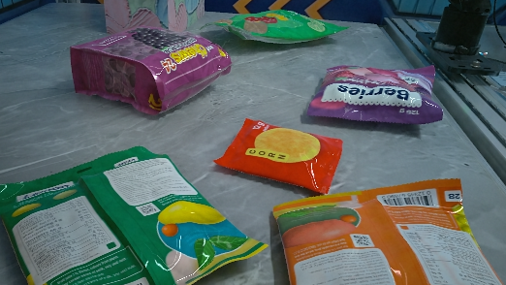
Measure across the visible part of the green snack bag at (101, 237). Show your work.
Actual size: about 12.7 cm
Edge pixels: (18, 262), (212, 206)
Size in the image = sqrt((212 - 18)^2 + (262 - 206)^2) = 202 px
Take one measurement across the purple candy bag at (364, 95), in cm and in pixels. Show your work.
Actual size: about 13.1 cm
Edge pixels: (315, 95), (431, 95)
Size in the image = 431 - 315 = 116 px
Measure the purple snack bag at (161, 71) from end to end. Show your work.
Actual size: about 17.1 cm
Edge pixels: (70, 59), (217, 79)
Size in the image = sqrt((217 - 70)^2 + (79 - 59)^2) = 148 px
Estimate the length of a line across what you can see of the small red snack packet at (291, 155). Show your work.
Actual size: about 9.9 cm
Edge pixels: (232, 140), (336, 167)
Size in the image = sqrt((336 - 232)^2 + (167 - 140)^2) = 107 px
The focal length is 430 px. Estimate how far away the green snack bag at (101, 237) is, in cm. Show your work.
Distance from the camera = focal length * actual size / size in the image = 430 * 12.7 / 202 = 27.0 cm
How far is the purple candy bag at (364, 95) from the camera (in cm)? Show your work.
Distance from the camera = focal length * actual size / size in the image = 430 * 13.1 / 116 = 48.6 cm
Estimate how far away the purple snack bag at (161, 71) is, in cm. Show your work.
Distance from the camera = focal length * actual size / size in the image = 430 * 17.1 / 148 = 49.7 cm
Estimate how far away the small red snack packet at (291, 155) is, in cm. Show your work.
Distance from the camera = focal length * actual size / size in the image = 430 * 9.9 / 107 = 39.8 cm
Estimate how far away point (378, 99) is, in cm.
46.3
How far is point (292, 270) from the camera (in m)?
0.265
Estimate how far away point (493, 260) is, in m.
0.305
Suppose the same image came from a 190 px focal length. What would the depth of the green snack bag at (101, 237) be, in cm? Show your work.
Distance from the camera = focal length * actual size / size in the image = 190 * 12.7 / 202 = 11.9 cm
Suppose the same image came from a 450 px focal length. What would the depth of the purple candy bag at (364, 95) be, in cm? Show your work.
Distance from the camera = focal length * actual size / size in the image = 450 * 13.1 / 116 = 50.8 cm
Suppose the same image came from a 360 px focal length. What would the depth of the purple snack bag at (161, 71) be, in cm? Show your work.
Distance from the camera = focal length * actual size / size in the image = 360 * 17.1 / 148 = 41.6 cm
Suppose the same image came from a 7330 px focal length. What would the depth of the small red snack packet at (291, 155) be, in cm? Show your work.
Distance from the camera = focal length * actual size / size in the image = 7330 * 9.9 / 107 = 678.2 cm
